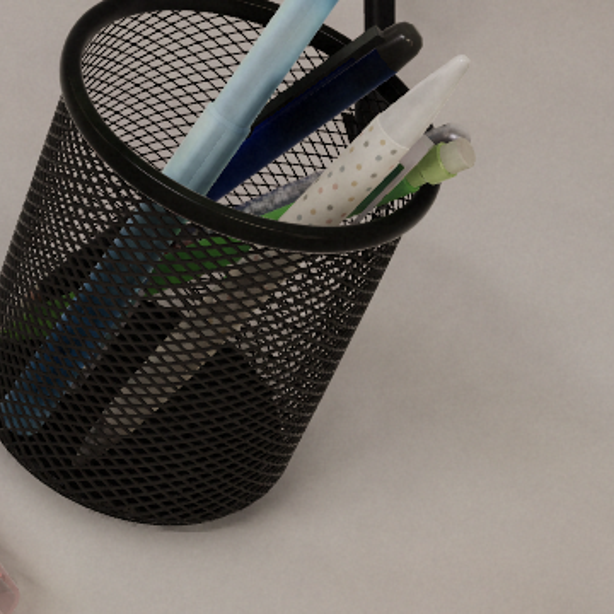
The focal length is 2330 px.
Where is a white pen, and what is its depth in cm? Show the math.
Position in the image: (410, 115)
Opposite edges: (364, 129), (407, 172)
Span in the image = √((407 − 364)² + (172 − 129)²) = 61 px
Real span ≈ 1.3 cm
Distance = focal length × real span / span in the image = 2330 × 1.3 / 61 = 49.7 cm
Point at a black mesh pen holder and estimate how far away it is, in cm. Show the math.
Position in the image: (208, 476)
Opposite edges: (34, 174), (346, 347)
Span in the image = √((346 − 34)² + (347 − 174)²) = 357 px
Real span ≈ 8.3 cm
Distance = focal length × real span / span in the image = 2330 × 8.3 / 357 = 54.2 cm
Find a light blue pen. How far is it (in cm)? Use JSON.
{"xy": [277, 53], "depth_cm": 52.1}
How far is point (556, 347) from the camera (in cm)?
67.0
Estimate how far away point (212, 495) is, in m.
0.577
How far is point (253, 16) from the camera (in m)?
0.563
